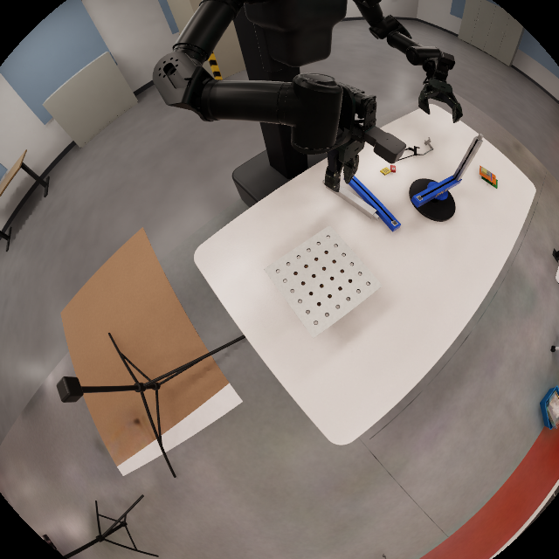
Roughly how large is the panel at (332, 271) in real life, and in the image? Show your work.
True size ~ 16.5 cm
Edges: (288, 303), (356, 254)
Size in pixels = sqrt((356 - 288)**2 + (303 - 254)**2) = 84 px
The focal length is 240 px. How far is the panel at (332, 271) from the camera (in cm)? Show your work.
Depth = focal length * true size / size in pixels = 240 * 16.5 / 84 = 47.1 cm
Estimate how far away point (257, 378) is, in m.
1.231
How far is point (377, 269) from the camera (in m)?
0.528
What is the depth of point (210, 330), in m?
1.352
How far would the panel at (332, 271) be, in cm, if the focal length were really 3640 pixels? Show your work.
Depth = focal length * true size / size in pixels = 3640 * 16.5 / 84 = 715.0 cm
